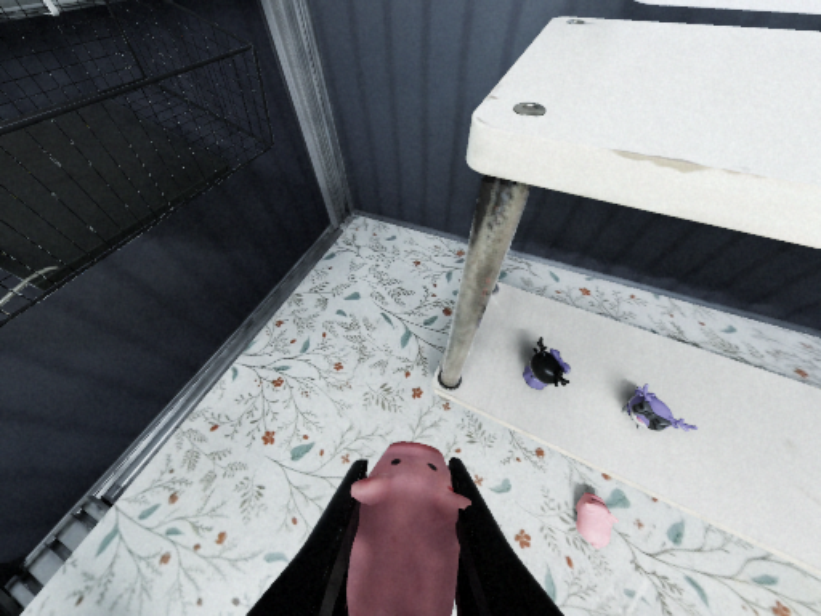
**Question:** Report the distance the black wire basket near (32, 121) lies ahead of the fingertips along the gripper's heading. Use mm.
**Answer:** Around 89 mm to go.

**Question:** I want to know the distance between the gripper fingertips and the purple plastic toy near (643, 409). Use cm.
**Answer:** The gap is 29.8 cm.

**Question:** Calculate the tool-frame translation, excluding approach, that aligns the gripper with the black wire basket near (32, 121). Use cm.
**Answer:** Go 18.3 cm left and 12.4 cm up.

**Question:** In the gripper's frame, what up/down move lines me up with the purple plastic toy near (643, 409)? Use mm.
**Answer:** You'd move 107 mm down.

